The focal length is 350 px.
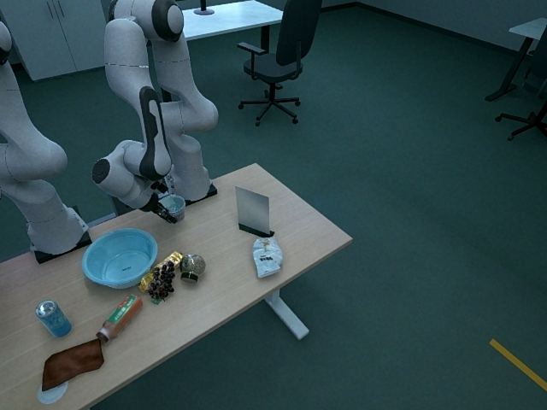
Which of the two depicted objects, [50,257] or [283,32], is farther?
[283,32]

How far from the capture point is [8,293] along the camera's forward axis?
1078 mm

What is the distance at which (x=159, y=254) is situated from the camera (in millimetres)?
1211

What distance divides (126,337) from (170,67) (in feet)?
2.67

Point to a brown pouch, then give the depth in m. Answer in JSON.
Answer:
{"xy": [88, 358], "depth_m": 0.934}

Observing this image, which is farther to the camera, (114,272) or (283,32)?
(283,32)

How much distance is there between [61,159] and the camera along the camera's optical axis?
993 mm

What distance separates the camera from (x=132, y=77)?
91.0 centimetres

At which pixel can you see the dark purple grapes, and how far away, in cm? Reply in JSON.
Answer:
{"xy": [168, 278], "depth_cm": 108.7}

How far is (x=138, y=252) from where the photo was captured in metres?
1.21

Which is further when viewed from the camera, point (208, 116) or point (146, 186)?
point (208, 116)

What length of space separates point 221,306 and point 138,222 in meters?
0.49

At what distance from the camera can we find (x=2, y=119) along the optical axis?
35.57 inches

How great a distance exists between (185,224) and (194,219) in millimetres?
40

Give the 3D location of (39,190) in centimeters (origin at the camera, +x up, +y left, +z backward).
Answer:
(4.5, 71.0, -104.9)

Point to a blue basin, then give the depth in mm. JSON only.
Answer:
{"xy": [107, 254], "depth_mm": 1171}

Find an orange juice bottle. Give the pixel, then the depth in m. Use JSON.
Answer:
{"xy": [119, 317], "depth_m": 0.989}

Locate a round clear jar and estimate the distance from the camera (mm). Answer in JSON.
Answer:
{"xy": [195, 264], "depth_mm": 1095}

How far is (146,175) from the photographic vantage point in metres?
0.97

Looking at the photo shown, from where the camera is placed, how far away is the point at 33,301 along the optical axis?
3.487 feet

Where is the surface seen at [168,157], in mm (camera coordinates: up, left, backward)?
(138, 304, -1002)

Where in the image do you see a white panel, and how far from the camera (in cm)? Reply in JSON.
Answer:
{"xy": [251, 207], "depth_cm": 123.5}

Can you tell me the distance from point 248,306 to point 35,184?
0.75 meters
